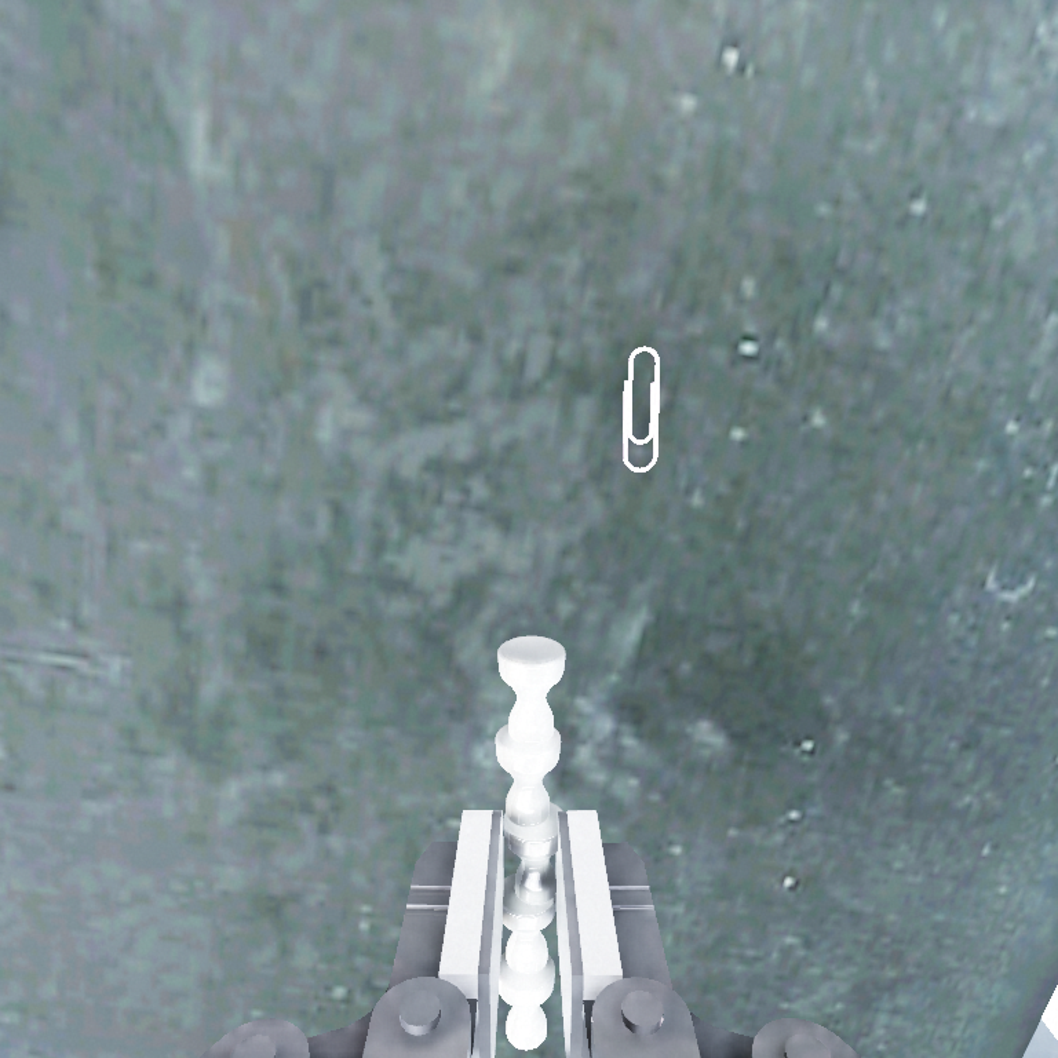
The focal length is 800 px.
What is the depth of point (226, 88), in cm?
15.5
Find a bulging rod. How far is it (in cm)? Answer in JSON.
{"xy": [531, 739], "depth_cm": 13.1}
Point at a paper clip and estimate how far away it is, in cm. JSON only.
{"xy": [655, 402], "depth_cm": 17.4}
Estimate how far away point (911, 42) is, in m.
0.156
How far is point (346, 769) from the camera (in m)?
0.199
